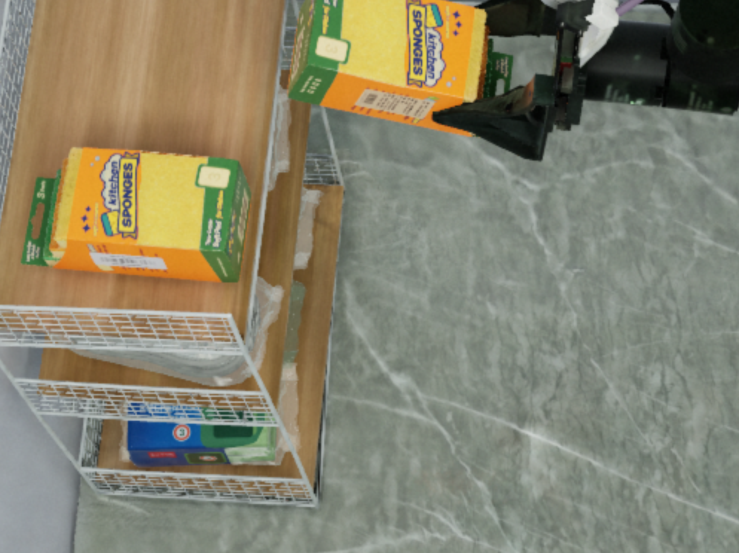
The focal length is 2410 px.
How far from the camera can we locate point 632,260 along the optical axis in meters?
2.15

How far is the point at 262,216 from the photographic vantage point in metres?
1.75

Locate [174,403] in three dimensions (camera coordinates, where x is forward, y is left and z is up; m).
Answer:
(1.840, 0.148, -0.097)

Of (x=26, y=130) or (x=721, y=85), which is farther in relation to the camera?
(x=26, y=130)

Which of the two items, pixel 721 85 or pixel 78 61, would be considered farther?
pixel 78 61

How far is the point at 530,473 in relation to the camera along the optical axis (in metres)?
2.09

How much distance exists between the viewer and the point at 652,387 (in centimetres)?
210.9

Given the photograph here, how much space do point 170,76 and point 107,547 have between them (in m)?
0.50

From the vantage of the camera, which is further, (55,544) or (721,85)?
(55,544)

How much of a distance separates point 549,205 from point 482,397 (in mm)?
191

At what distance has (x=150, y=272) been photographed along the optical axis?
1.73 m

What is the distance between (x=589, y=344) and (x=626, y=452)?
0.10 meters

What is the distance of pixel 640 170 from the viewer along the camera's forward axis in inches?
85.88

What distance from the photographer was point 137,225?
1.68m

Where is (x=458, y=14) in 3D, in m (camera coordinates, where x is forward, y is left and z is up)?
(1.674, -0.062, 0.183)

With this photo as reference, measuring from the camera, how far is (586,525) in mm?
2071

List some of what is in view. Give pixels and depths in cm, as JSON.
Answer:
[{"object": "cleaning sponge pack", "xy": [406, 33], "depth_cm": 166.0}, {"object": "shelf", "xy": [199, 57], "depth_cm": 179.5}]

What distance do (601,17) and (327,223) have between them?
66.9cm
